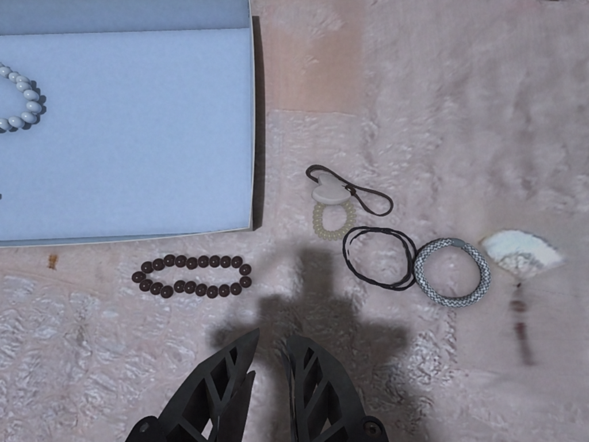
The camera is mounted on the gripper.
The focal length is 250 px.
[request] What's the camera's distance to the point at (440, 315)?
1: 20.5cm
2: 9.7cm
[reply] 1: 20.5cm
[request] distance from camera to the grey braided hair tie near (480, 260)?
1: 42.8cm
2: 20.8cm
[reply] 2: 20.8cm
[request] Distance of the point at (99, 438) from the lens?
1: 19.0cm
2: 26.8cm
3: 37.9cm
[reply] 1: 19.0cm
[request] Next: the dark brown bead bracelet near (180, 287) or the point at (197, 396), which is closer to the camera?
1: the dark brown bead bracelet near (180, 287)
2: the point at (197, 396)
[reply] 2: the point at (197, 396)
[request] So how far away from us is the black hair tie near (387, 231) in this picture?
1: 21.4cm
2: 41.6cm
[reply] 1: 21.4cm
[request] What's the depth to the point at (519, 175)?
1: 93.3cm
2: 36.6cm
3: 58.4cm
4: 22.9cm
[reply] 4: 22.9cm
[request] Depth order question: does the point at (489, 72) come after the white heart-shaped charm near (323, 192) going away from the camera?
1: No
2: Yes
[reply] 2: Yes
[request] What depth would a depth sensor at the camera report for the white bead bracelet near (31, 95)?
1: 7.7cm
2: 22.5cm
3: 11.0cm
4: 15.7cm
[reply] 2: 22.5cm
